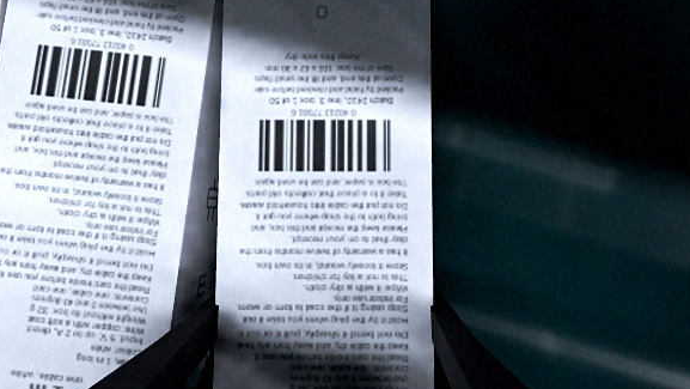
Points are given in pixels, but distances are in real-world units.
> dist the spot at column 116, row 98 to the spot at column 236, row 311?
7.2cm
> So how far away from us is the spot at column 28, row 114 in this picture?
9.0cm
> Estimate the camera's range to the spot at column 452, row 330.
6.9cm
> I want to know how far the spot at column 258, row 285 is from the camera.
8.3cm
